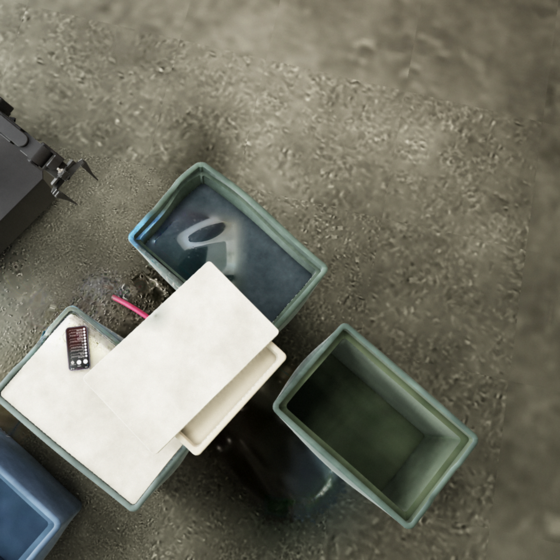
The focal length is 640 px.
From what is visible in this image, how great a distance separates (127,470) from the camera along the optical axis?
6.877ft

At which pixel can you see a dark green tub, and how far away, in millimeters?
(352, 399), 2597 millimeters

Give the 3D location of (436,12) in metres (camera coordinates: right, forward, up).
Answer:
(0.737, 3.014, 1.261)

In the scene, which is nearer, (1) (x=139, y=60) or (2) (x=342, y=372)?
(2) (x=342, y=372)

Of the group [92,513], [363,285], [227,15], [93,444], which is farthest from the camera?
[227,15]

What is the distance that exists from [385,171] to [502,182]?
531 millimetres

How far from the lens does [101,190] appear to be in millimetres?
2729

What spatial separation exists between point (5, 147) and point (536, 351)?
2.318m

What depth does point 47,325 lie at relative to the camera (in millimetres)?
2601

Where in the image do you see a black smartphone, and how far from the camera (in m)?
(78, 336), 2.160 m

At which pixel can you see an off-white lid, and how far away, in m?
(188, 339), 2.089 m

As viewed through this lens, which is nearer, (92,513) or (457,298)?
(92,513)

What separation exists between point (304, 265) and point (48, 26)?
1.641 m

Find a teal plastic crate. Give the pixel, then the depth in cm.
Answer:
(38, 433), 209.1 cm

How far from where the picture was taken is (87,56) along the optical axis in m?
2.846

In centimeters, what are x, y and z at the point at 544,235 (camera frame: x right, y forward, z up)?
(117.0, 282.9, 19.8)

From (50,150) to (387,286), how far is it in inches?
57.37

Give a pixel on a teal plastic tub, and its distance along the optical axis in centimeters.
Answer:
[174,194], 232.8 centimeters

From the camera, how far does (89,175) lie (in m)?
2.738

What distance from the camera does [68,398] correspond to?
2.128 m

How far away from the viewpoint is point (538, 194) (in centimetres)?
286.6

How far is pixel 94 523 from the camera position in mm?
2464
